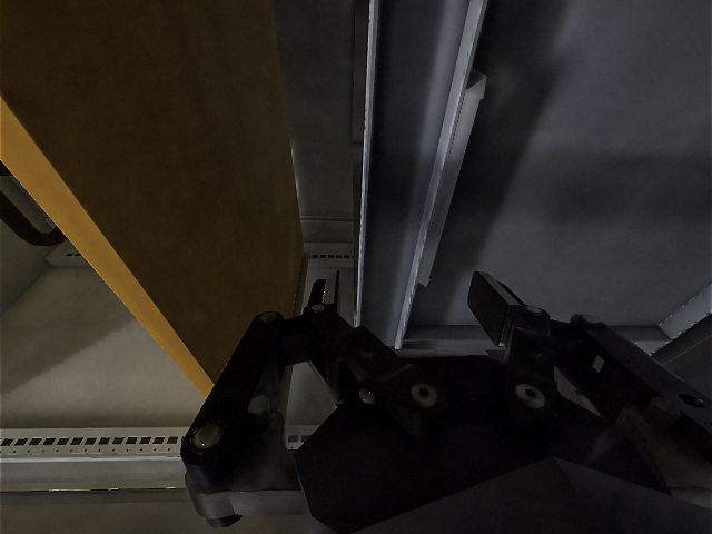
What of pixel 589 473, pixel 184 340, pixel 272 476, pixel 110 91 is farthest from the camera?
pixel 184 340

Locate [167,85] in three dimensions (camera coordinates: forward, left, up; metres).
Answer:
(0.231, 0.149, 0.144)

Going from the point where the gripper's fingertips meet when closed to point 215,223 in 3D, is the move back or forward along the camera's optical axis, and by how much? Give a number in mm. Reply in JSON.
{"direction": "forward", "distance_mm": 147}

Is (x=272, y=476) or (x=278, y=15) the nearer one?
(x=272, y=476)

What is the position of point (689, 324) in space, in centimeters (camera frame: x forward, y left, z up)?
(27.1, -30.8, -5.3)

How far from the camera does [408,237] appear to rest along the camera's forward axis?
0.21 metres

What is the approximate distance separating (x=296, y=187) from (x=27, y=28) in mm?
710

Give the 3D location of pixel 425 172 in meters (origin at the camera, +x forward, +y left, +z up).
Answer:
(0.173, -0.041, 0.056)

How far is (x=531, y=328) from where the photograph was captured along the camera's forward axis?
106 mm

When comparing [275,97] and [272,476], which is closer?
[272,476]

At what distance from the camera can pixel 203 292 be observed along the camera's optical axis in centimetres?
29.1

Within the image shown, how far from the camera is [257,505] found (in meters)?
0.07

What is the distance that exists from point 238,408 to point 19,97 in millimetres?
170

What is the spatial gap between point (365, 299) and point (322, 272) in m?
0.68

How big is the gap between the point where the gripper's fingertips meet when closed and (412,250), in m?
0.05

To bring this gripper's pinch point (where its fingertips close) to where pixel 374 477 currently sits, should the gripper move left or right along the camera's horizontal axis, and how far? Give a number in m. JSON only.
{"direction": "left", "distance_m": 0.023}

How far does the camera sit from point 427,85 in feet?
0.46

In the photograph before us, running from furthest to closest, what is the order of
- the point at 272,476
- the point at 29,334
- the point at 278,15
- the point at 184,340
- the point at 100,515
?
the point at 29,334 > the point at 278,15 > the point at 100,515 > the point at 184,340 > the point at 272,476

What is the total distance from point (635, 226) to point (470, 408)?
0.740 ft

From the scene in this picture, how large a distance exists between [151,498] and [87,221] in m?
0.56

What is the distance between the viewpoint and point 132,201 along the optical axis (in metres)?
0.20

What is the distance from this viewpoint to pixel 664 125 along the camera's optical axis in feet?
0.53

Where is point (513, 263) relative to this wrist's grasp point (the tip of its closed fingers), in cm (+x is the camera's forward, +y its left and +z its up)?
(6.3, -9.8, 1.0)

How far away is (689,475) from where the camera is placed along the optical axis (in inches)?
2.66

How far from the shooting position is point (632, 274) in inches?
9.60

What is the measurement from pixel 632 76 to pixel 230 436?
0.742 ft

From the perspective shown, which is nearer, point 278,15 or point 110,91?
point 110,91
